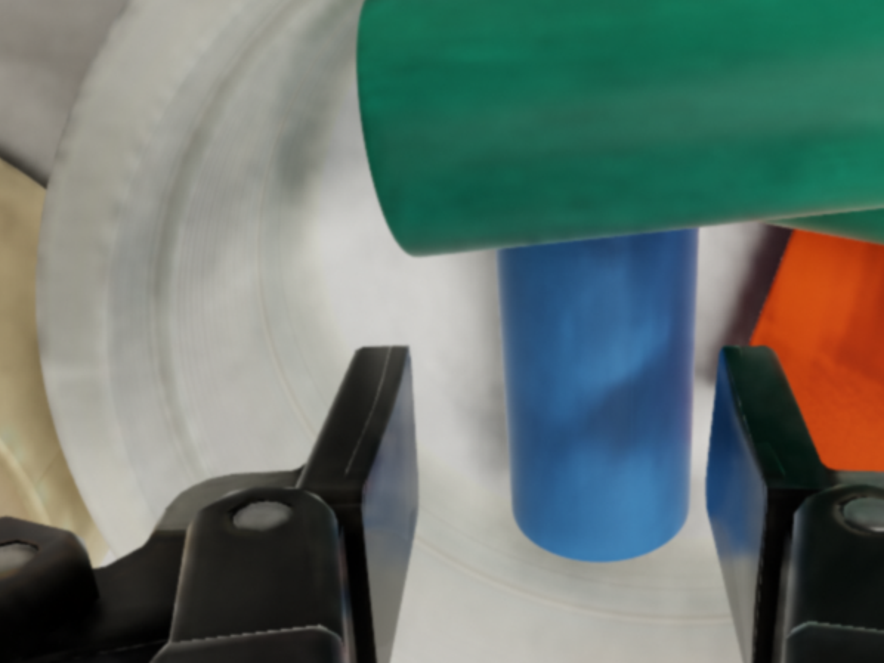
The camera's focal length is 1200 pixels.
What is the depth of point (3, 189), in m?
0.188
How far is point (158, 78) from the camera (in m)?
0.121
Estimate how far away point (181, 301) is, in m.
0.150
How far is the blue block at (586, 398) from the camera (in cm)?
18.6
